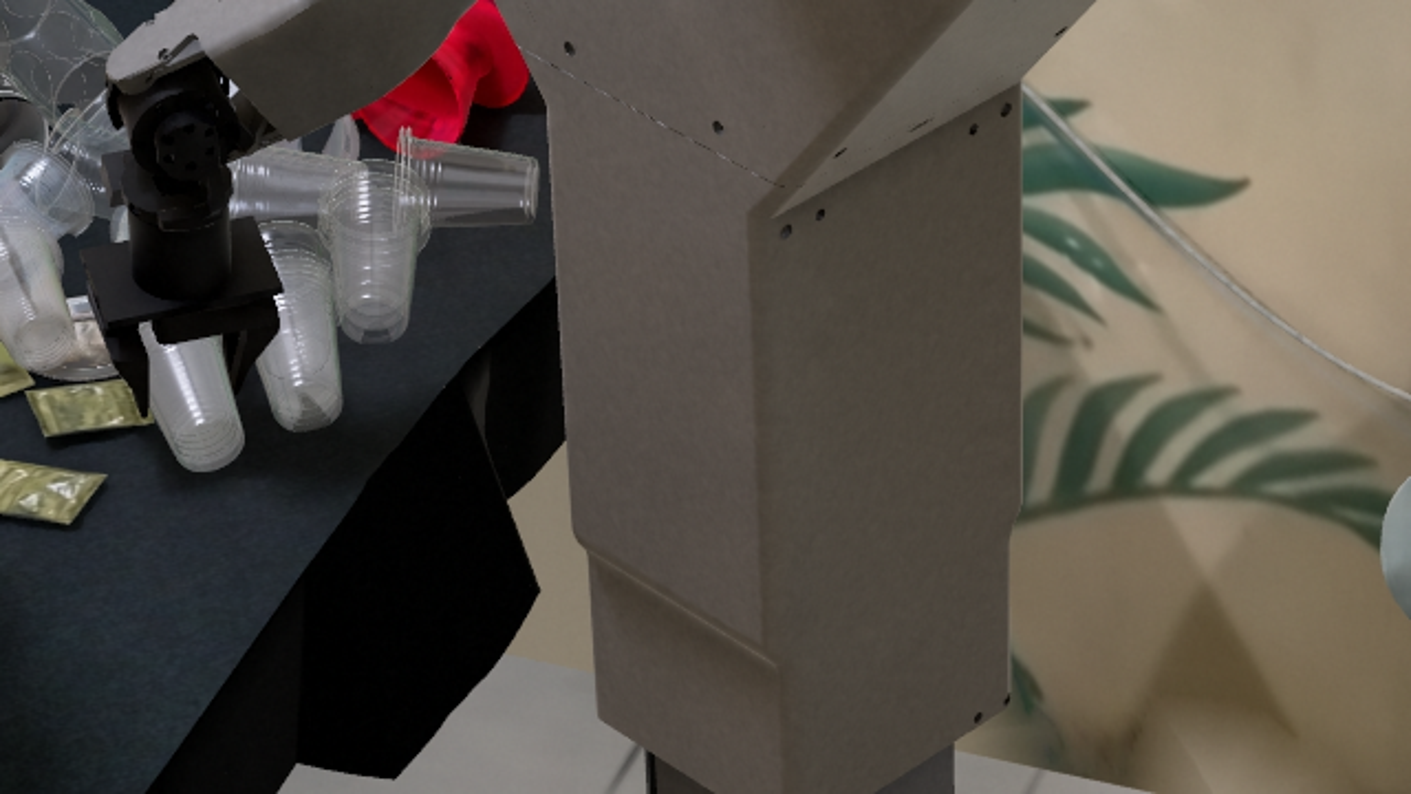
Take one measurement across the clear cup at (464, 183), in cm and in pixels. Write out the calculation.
Physical size ~ 4.9 cm
Opposite edges: (455, 227), (473, 148)
Size in the image = sqrt((473 - 455)**2 + (227 - 148)**2) = 81 px
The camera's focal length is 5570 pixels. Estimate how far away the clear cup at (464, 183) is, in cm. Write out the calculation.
Depth = focal length * physical size / size in the image = 5570 * 4.9 / 81 = 337.0 cm
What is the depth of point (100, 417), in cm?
324.9
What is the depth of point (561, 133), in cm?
272.9
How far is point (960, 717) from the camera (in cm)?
292.3
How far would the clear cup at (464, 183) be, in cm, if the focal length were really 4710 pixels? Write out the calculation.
Depth = focal length * physical size / size in the image = 4710 * 4.9 / 81 = 284.9 cm
